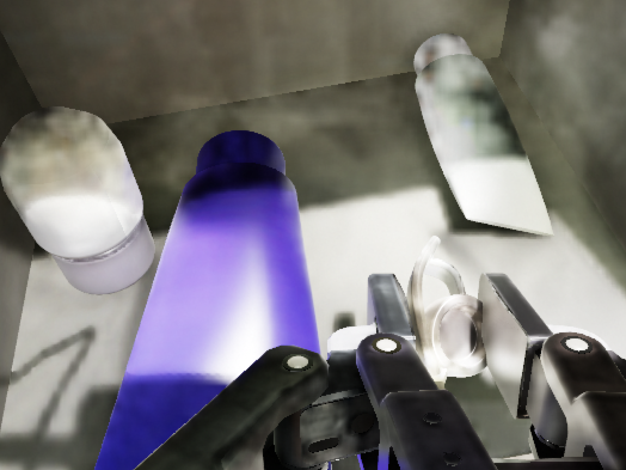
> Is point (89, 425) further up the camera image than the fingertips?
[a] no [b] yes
a
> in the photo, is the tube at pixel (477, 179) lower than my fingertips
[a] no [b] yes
a
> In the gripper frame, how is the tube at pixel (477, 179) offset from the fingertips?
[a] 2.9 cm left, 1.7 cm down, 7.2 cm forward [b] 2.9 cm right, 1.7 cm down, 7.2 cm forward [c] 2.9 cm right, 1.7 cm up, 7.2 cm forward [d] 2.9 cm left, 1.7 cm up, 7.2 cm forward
c
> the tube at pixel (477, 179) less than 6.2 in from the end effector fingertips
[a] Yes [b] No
a
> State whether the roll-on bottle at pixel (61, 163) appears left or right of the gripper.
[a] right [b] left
b
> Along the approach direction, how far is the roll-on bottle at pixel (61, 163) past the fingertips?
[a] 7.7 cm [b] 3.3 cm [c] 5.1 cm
b
